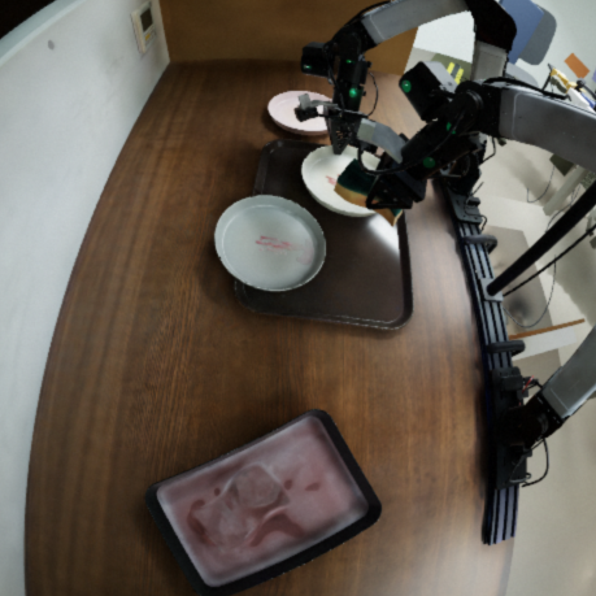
- For the log: distance between the black tray at pixel (295, 486) and the pale blue grey plate at pixel (255, 240), in meters? Use a full sentence.
- The 3D distance between the black tray at pixel (295, 486) and the pale blue grey plate at pixel (255, 240) comes to 0.385 metres.
- 0.09 metres wide hole, the pale blue grey plate at pixel (255, 240) pass or not
- No
